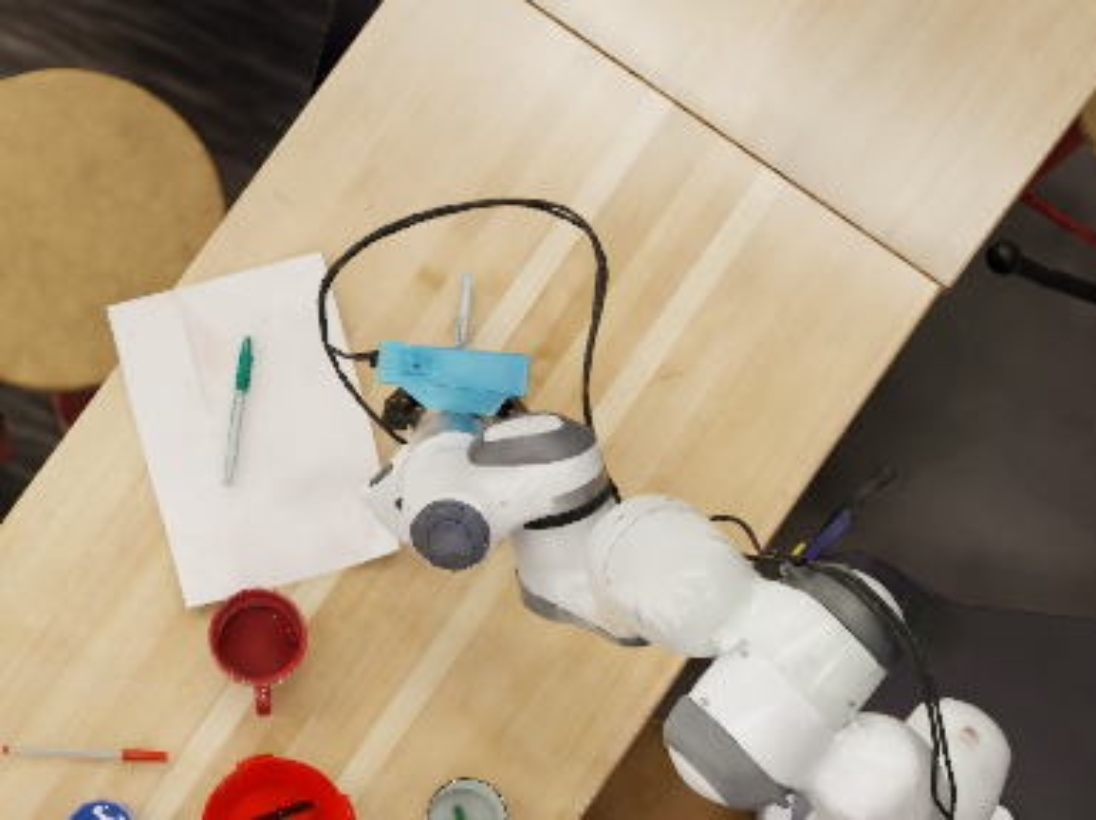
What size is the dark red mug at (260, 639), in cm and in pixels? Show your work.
Real size ≈ 9.2 cm
Edge pixels: (225, 598), (290, 675)
Size in pixels = sqrt((290 - 225)^2 + (675 - 598)^2) = 101 px
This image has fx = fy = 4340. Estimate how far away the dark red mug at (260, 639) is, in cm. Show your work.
Depth = focal length * real size / size in pixels = 4340 * 9.2 / 101 = 395.3 cm
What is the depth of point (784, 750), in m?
3.420
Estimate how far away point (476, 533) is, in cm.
369.6
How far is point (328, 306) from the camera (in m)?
4.069
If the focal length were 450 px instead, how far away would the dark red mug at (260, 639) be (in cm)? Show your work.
Depth = focal length * real size / size in pixels = 450 * 9.2 / 101 = 41.0 cm
